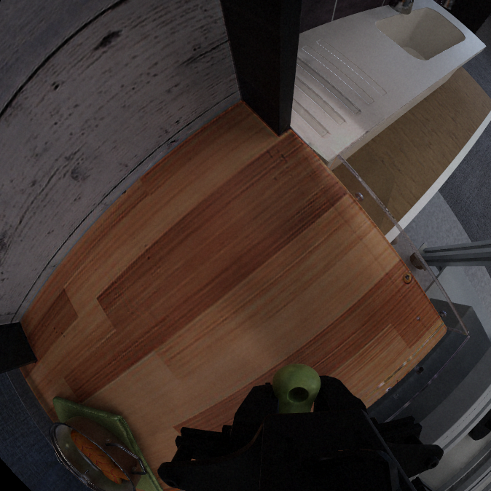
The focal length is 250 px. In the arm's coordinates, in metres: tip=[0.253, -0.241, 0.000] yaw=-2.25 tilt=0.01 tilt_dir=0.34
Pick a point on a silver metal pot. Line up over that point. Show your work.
Silver metal pot: at (123, 452)
Spot straight below the gripper: (290, 372)
Error right in the picture ≈ -0.140 m
Error up in the picture ≈ -0.095 m
Picture right, in the arm's axes = (cos(yaw), sin(yaw)) = (cos(-2.25), sin(-2.25)) = (-0.628, -0.778)
Picture up, in the arm's axes = (-sin(yaw), cos(yaw)) = (0.778, -0.628)
Move = error right * picture right + error up * picture up = -0.140 * (-0.628, -0.778) + (-0.095) * (0.778, -0.628) = (0.014, 0.169) m
Target = tip + move = (0.253, -0.241) + (0.014, 0.169) = (0.267, -0.072) m
Distance to move = sqrt(0.014^2 + 0.169^2) = 0.170 m
Lined up before the move (within 0.02 m)? 0.170 >= 0.02, so no
